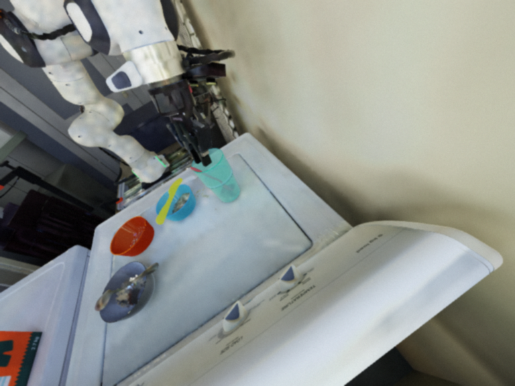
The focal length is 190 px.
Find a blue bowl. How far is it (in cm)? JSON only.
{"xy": [190, 209], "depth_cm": 54.8}
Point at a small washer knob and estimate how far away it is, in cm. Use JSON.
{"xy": [289, 275], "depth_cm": 27.2}
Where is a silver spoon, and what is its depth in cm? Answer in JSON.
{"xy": [104, 298], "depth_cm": 39.7}
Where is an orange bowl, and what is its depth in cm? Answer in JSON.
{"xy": [137, 237], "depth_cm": 58.3}
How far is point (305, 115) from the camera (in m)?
0.415
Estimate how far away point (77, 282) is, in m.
0.597
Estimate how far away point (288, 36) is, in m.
0.319
